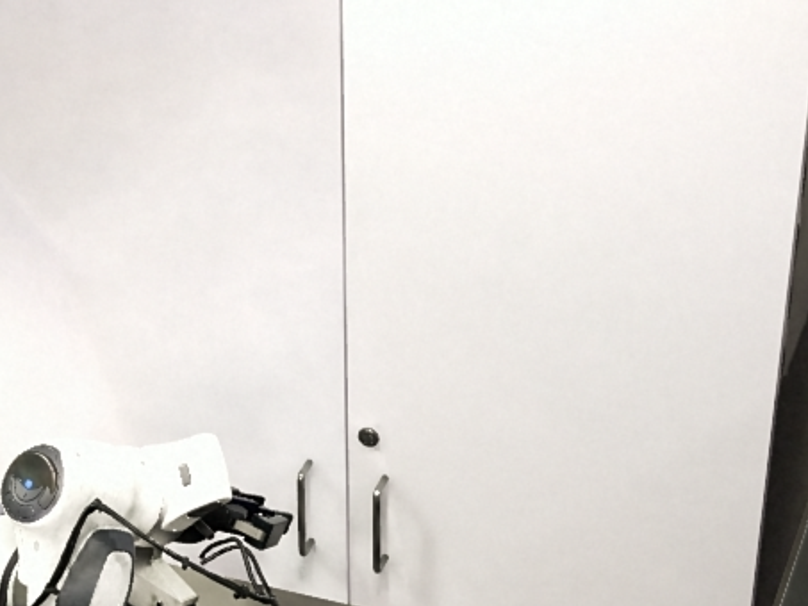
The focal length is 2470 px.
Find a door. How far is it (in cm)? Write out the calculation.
Pixel: (534, 253)
Opposite edges: (348, 346), (784, 346)
Size in pixels = 784 - 348 = 436 px
Actual size ≈ 41.4 cm
Distance from the camera = focal length × actual size / size in pixels = 2470 × 41.4 / 436 = 234.5 cm
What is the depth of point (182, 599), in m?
2.235
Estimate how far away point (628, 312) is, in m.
2.203
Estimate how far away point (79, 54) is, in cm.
225.2
